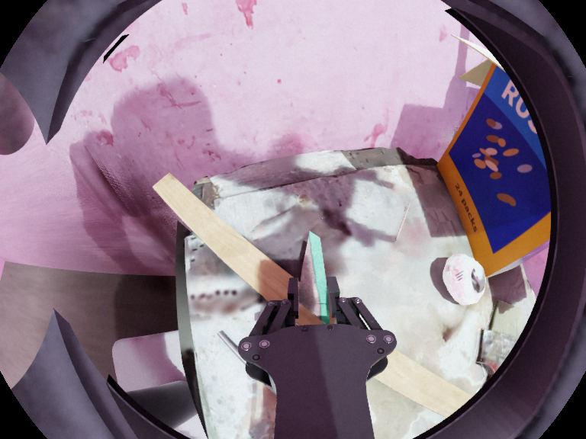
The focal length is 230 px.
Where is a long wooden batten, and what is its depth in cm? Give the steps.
Pixel: (207, 229)
Endpoints: (212, 251), (232, 227)
Size in pixels = sqrt((232 - 212)**2 + (251 - 227)**2) = 31 px
Real size ~ 3.8 cm
Depth = focal length * real size / size in pixels = 230 * 3.8 / 31 = 28.2 cm
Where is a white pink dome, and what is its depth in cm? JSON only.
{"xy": [469, 273], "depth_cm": 20.1}
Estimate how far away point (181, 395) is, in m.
0.424
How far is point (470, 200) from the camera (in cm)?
26.7
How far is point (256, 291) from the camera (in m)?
0.233
